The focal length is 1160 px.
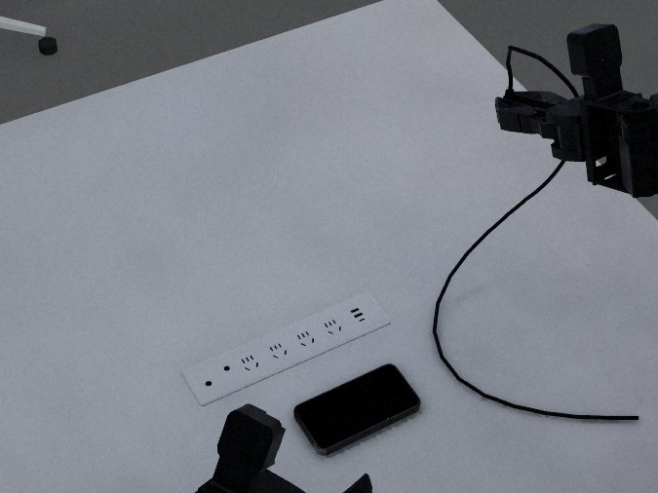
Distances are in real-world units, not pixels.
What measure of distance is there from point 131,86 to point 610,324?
0.866 meters

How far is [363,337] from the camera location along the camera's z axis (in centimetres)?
157.1

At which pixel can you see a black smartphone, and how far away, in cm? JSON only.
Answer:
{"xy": [373, 408], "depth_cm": 147.6}

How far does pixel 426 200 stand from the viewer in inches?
68.90

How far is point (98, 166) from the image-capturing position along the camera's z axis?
1.783m

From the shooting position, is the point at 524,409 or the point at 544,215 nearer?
the point at 524,409

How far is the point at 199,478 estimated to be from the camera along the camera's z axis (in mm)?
1420

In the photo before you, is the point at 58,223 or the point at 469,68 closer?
the point at 58,223

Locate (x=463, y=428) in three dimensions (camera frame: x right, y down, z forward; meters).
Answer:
(0.172, 0.233, 1.476)

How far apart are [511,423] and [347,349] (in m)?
0.240

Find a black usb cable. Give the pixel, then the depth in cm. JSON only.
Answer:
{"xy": [525, 199], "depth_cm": 151.3}

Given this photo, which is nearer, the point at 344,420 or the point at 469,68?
the point at 344,420

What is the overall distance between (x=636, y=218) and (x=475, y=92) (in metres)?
0.362

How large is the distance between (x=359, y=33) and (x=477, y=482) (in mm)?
903

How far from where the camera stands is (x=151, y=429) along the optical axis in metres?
1.467

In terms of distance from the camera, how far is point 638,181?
1.191 metres

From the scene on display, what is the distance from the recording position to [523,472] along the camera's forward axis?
1.434 m

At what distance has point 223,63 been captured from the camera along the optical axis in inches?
76.98

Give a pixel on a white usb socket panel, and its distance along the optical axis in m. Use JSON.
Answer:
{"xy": [311, 340], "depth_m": 1.561}

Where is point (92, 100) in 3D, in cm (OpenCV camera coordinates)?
(-38.1, -23.5, 188.4)
